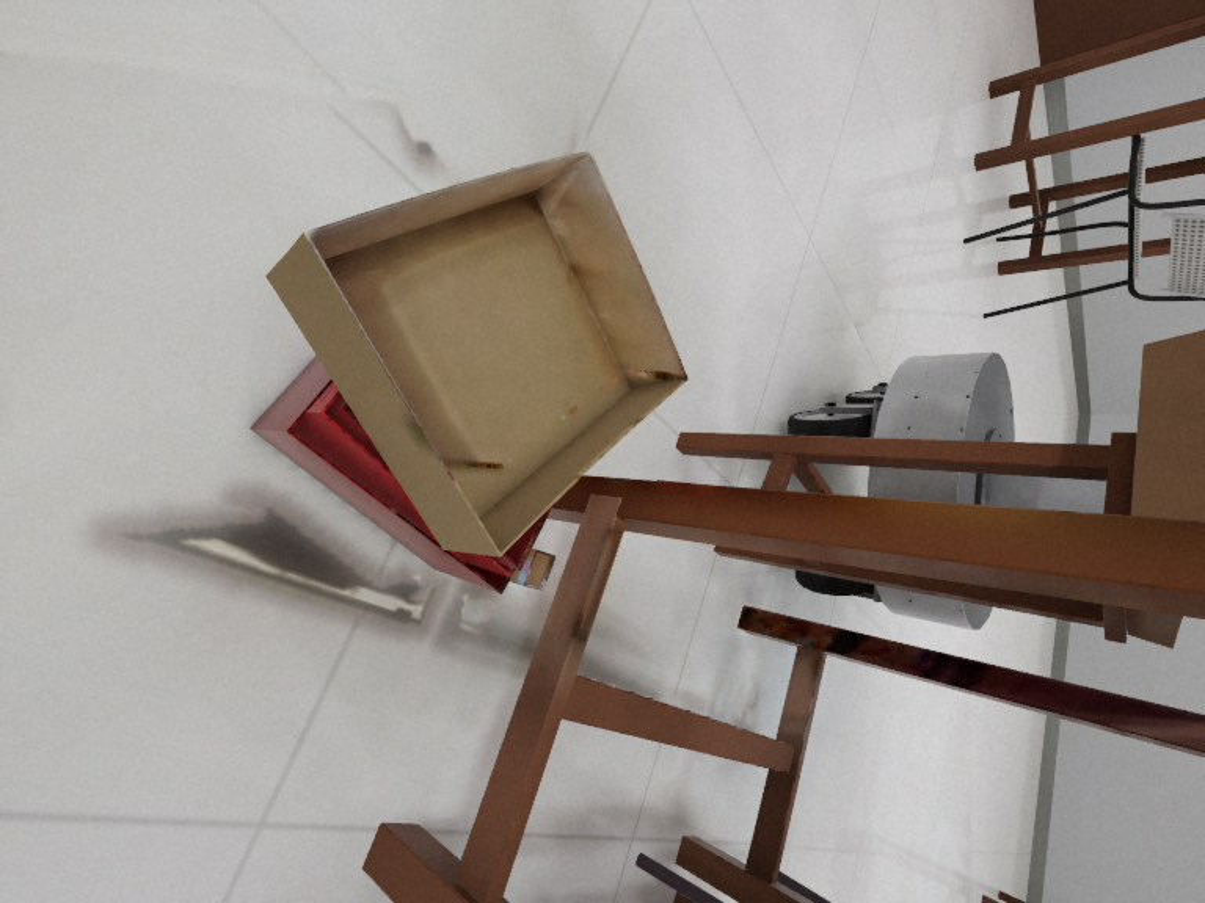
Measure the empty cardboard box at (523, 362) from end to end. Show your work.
Physical span ≈ 25.9 cm
Edges: (416, 196), (591, 468)
Span in pixels = √((591 - 416)² + (468 - 196)²) = 323 px
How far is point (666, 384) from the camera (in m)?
0.67
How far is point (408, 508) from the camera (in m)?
0.56
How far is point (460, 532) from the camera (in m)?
0.46
